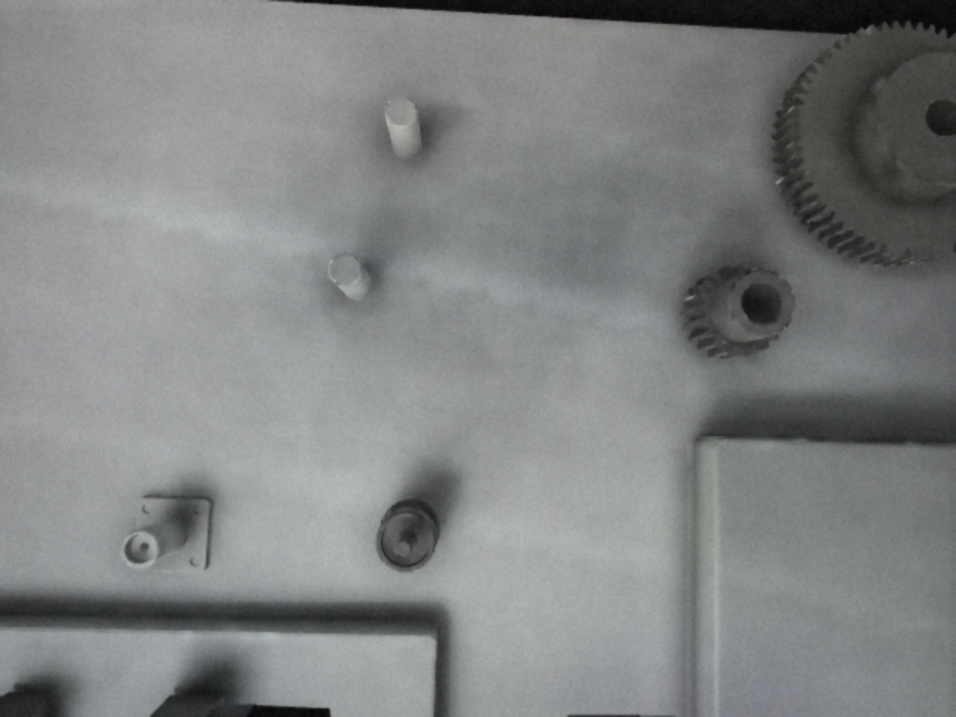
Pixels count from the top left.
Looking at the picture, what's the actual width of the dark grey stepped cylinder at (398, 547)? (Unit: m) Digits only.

0.013

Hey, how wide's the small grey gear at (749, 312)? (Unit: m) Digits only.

0.027

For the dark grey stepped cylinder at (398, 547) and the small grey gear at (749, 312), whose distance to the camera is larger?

small grey gear

